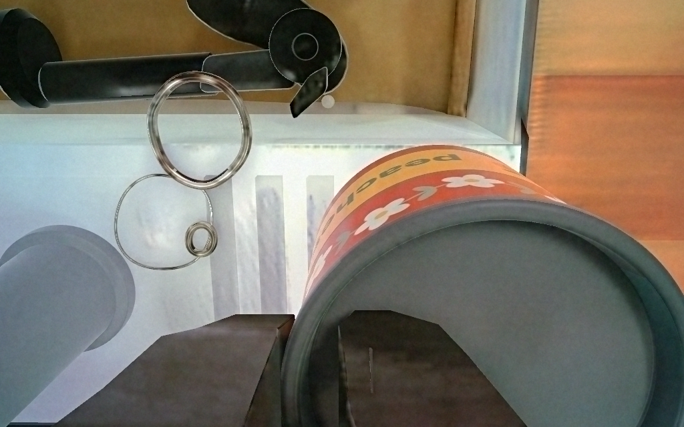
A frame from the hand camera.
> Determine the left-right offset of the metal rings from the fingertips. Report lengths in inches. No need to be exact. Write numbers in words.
two inches left
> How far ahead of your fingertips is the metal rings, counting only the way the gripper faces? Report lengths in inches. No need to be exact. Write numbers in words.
four inches
